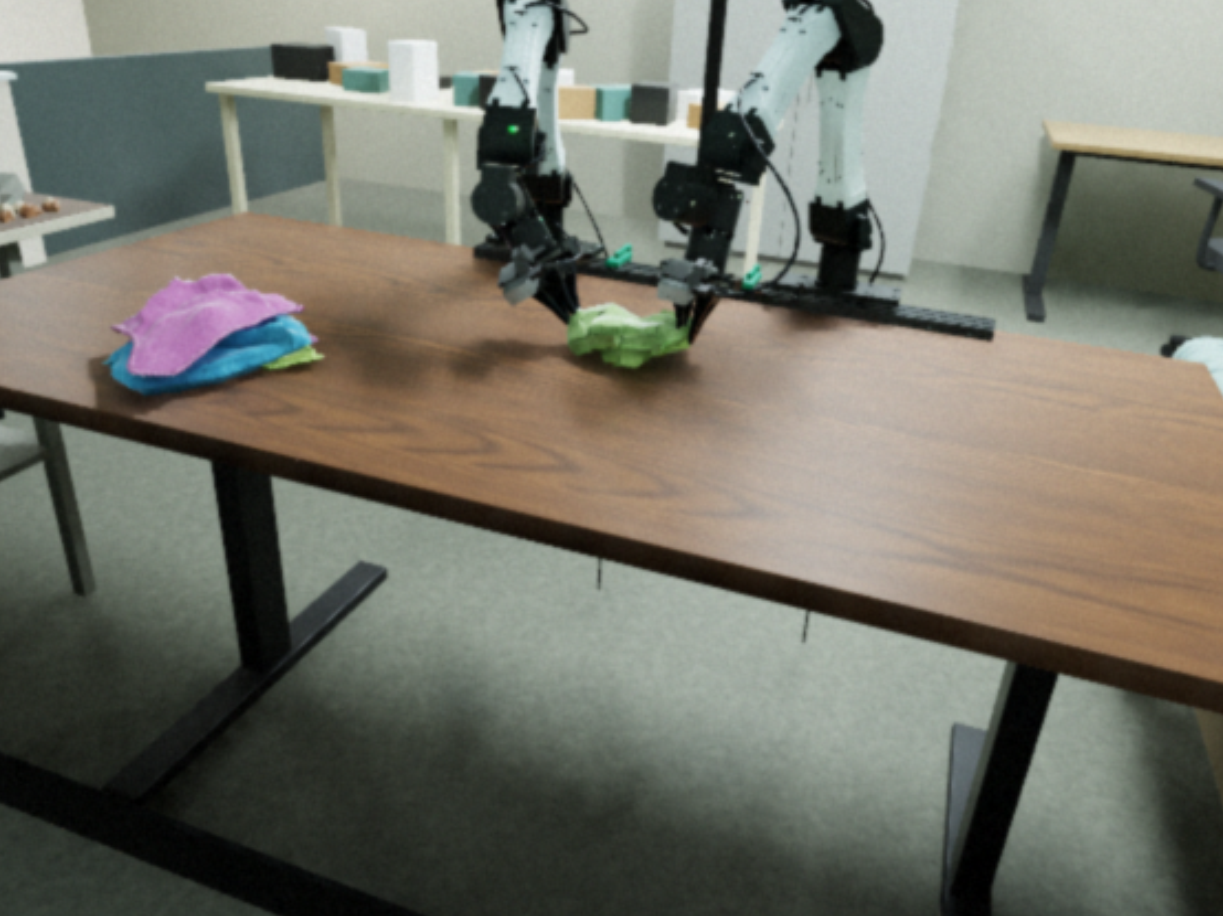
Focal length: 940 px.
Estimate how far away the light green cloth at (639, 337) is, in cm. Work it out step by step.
Physical size ≈ 16.2 cm
Edge pixels: (567, 331), (688, 342)
Size in pixels = √((688 - 567)² + (342 - 331)²) = 121 px
Depth = focal length × physical size / size in pixels = 940 × 16.2 / 121 = 125.9 cm
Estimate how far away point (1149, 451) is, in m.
1.088
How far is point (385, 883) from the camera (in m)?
1.351
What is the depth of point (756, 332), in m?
1.381
